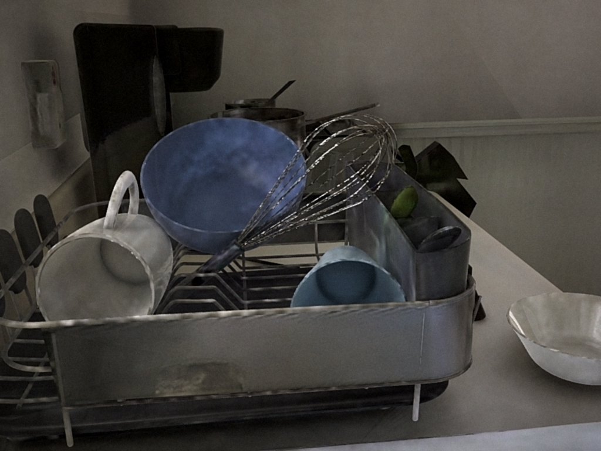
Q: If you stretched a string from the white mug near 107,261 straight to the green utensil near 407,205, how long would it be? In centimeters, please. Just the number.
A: 30.4
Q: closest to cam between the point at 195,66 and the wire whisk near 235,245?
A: wire whisk near 235,245
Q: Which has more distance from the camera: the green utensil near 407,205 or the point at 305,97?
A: point at 305,97
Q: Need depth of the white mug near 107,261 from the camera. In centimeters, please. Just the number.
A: 64.3
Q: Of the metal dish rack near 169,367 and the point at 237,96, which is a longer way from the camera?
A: point at 237,96
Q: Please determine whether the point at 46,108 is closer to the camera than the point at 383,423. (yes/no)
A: no
